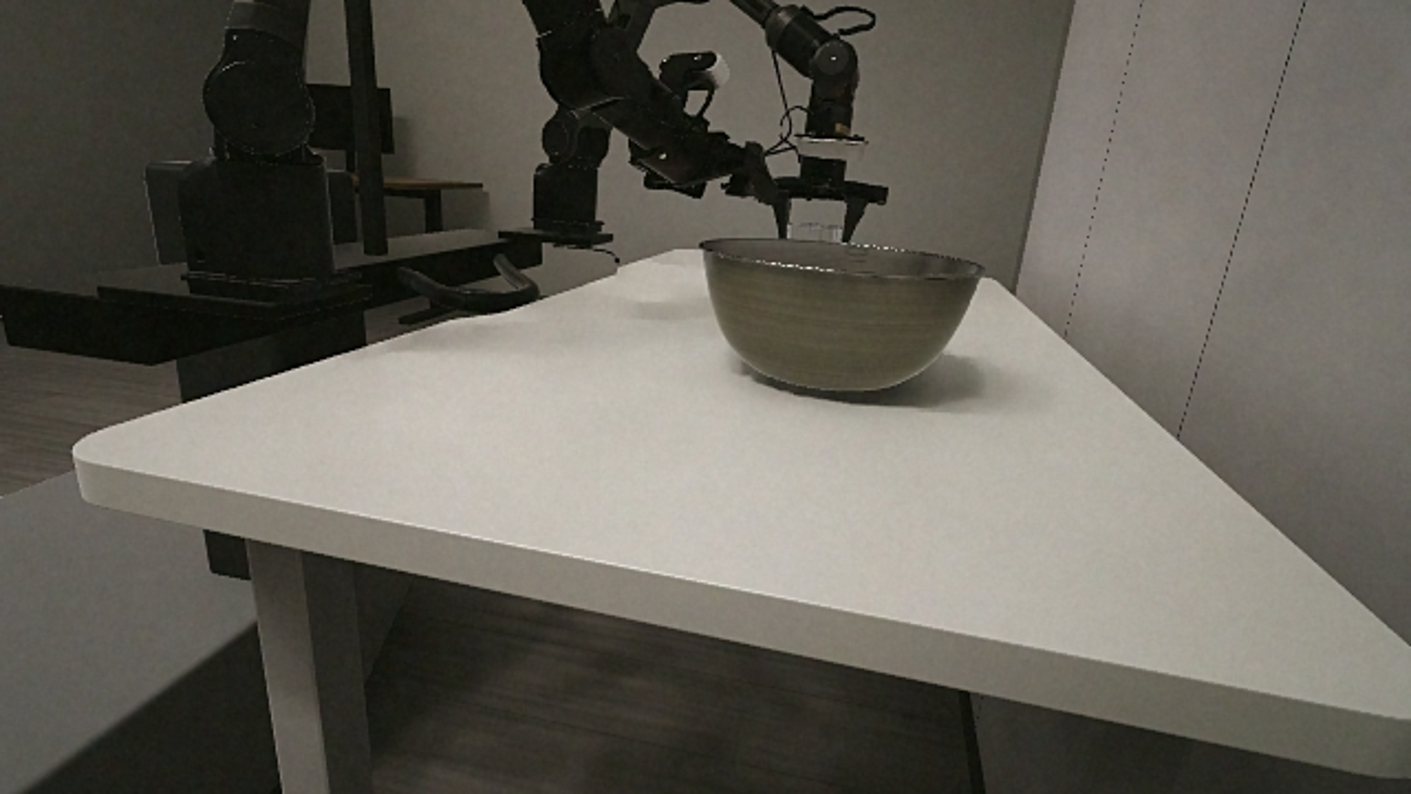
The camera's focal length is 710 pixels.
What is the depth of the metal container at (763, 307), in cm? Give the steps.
True span ≈ 17.7 cm
Edges: (712, 306), (958, 326)
Span in the image = √((958 - 712)² + (326 - 306)²) = 247 px
Distance from the camera = focal length × true span / span in the image = 710 × 17.7 / 247 = 50.9 cm
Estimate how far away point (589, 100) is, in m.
0.593
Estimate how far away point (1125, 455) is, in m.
0.442
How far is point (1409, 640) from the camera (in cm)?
31.8
